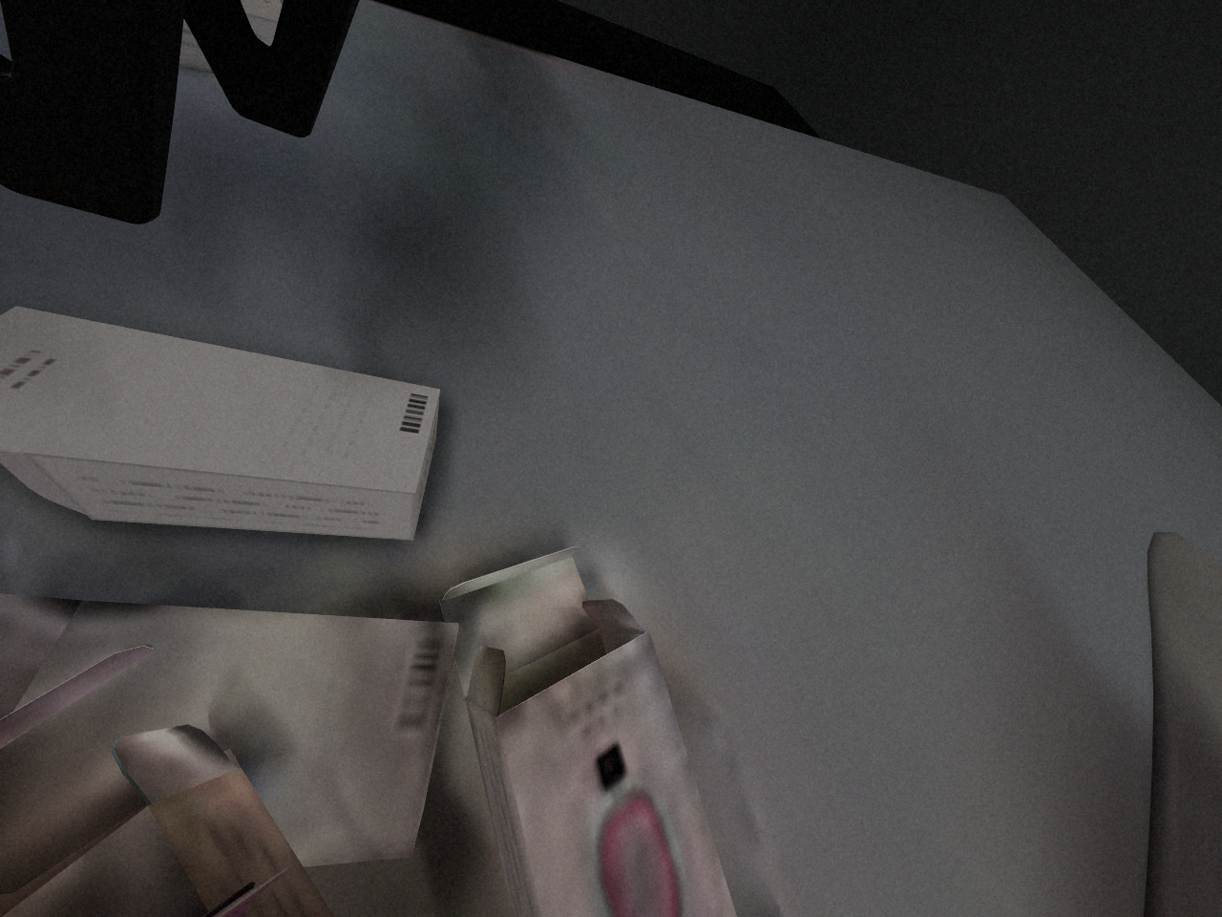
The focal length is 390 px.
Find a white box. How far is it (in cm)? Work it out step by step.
Position in the image: (316, 457)
Edge pixels: (188, 526), (224, 346)
Size in pixels = sqrt((224 - 188)^2 + (526 - 346)^2) = 184 px
Actual size ≈ 5.4 cm
Depth = focal length * actual size / size in pixels = 390 * 5.4 / 184 = 11.4 cm
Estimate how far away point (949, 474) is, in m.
0.322
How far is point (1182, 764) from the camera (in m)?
0.255
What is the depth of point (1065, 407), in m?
0.536
